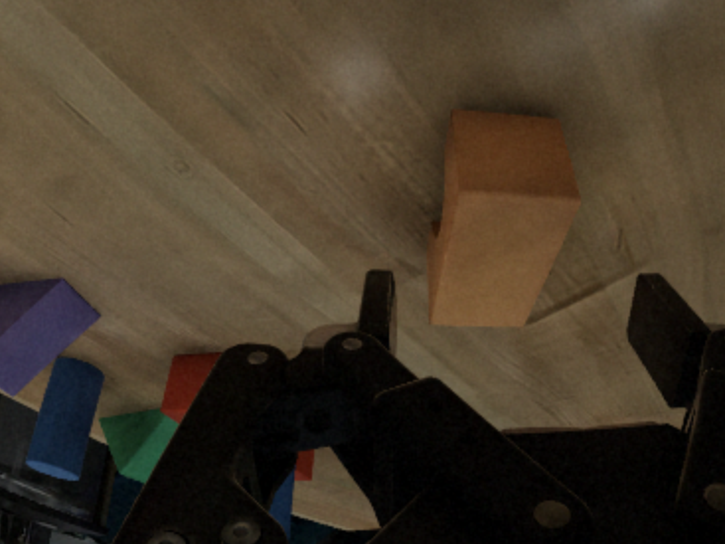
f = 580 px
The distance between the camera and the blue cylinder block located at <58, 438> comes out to 33 centimeters.
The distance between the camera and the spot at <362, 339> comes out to 12 centimeters.
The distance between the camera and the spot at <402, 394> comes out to 9 centimeters.
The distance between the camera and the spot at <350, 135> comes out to 20 centimeters.
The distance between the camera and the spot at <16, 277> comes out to 29 centimeters.
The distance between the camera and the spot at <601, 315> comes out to 29 centimeters.
